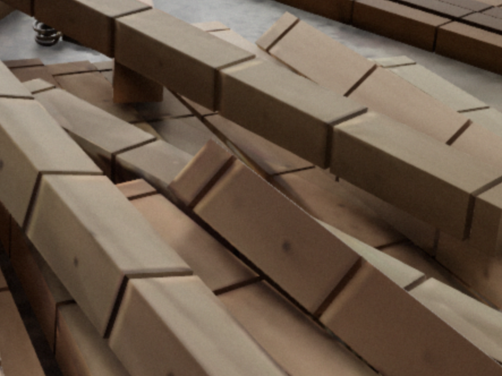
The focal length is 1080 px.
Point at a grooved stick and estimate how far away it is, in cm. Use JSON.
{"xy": [200, 369], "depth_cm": 26.9}
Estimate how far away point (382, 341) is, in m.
0.29
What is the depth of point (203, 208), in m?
0.33
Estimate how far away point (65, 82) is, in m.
0.50
